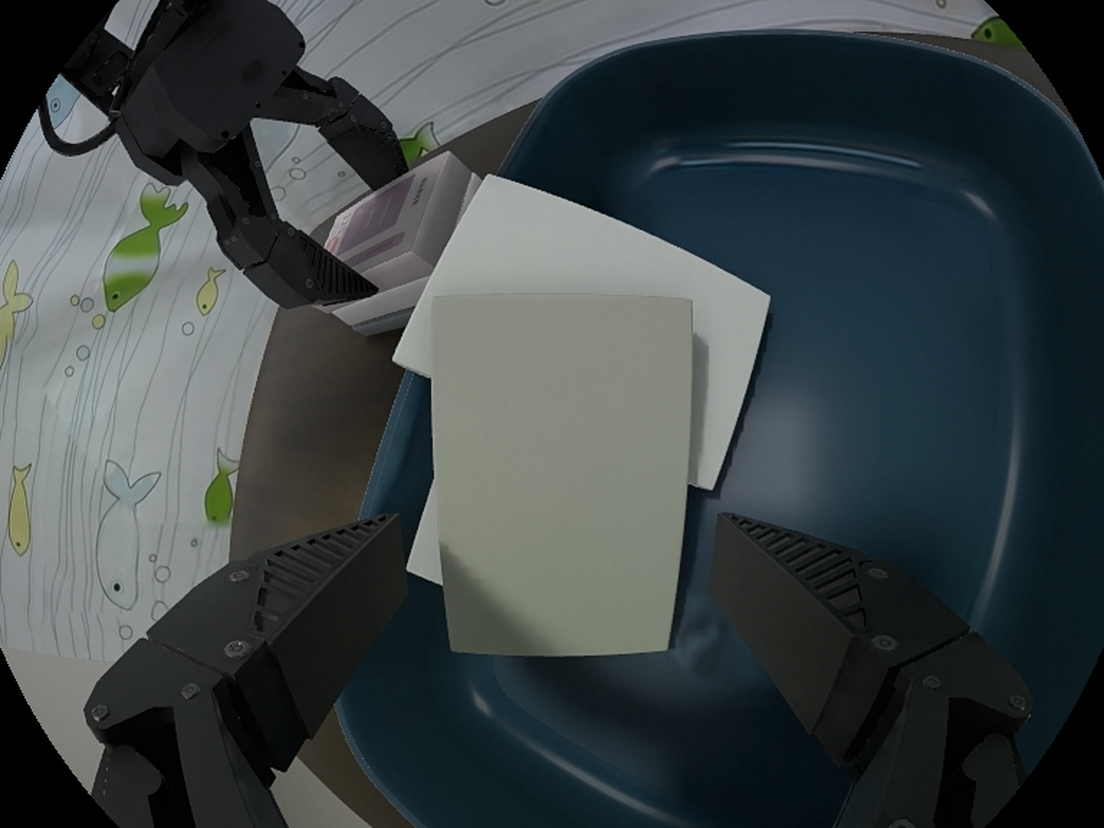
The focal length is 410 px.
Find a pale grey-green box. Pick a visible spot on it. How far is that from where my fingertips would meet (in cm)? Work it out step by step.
Where the fingertips would meet: pixel (558, 538), depth ~ 13.1 cm
Pale grey-green box: pixel (542, 410), depth ~ 11.6 cm
Ahead = object depth - fingertip depth = 11.6 - 13.1 = -1.5 cm
Right of the fingertips ~ -0.5 cm
Down from the fingertips ~ -4.2 cm
Distance = sqrt(ahead**2 + right**2 + down**2) = sqrt((-1.5)**2 + (-0.5)**2 + (-4.2)**2) = 4.5 cm
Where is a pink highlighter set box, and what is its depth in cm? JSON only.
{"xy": [407, 249], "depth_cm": 18.1}
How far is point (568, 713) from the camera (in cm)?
14.4
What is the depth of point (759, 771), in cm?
10.0
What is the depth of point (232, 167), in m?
0.122
